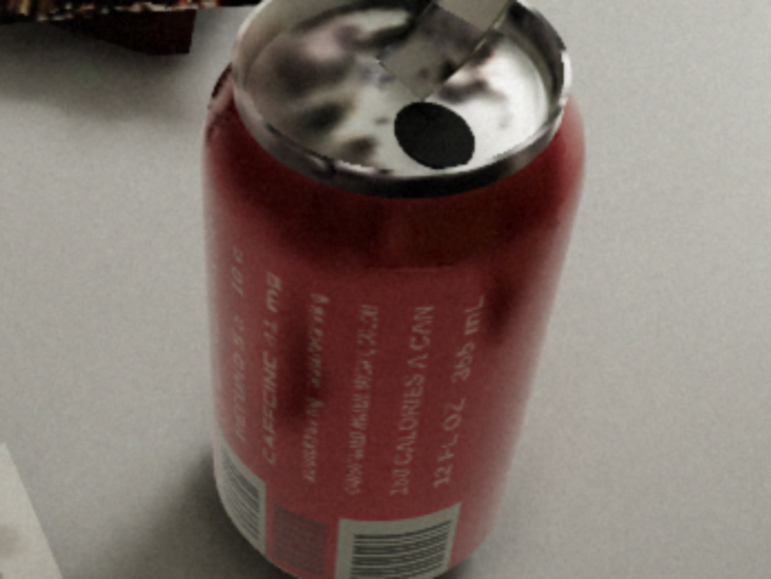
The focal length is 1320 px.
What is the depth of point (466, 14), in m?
0.214
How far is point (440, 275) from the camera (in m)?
0.205
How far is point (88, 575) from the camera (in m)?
0.291
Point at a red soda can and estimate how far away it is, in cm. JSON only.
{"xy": [342, 212], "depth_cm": 20.2}
